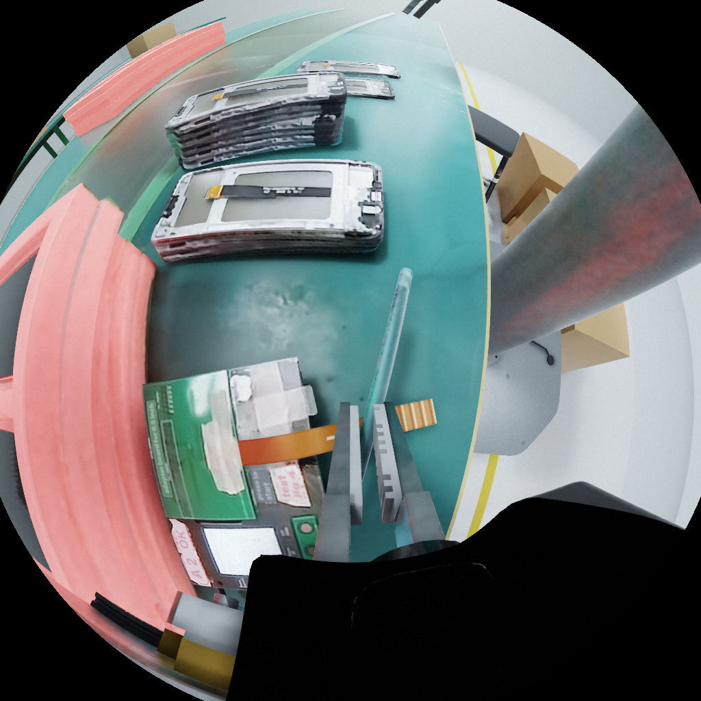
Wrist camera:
the phone screen at [302, 197] left or right of hand ... left
forward end effector travel left to the phone screen at [302, 197] ... 9.7 centimetres
Vertical direction from the gripper axis to the phone screen at [302, 197] in wrist view ... up
